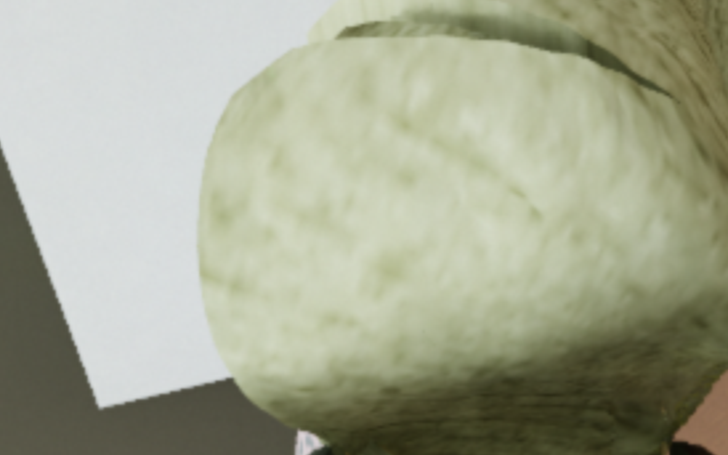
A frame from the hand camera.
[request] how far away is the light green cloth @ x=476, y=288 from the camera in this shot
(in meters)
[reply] 0.045
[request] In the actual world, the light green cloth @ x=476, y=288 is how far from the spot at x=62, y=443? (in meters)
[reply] 0.927
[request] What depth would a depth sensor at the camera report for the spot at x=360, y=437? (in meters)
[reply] 0.071
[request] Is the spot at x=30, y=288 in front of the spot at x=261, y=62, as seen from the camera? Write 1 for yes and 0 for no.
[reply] 0
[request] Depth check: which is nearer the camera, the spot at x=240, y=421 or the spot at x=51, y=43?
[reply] spot at x=51, y=43
